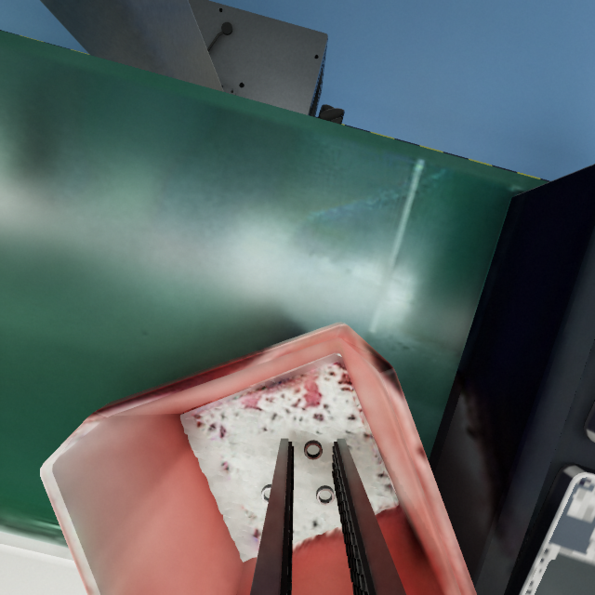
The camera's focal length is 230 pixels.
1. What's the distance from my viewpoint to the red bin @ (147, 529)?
9.8 cm
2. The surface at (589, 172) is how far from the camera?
9.8 cm
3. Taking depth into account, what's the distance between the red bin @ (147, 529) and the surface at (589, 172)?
24.7 cm
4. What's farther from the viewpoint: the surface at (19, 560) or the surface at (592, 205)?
the surface at (19, 560)
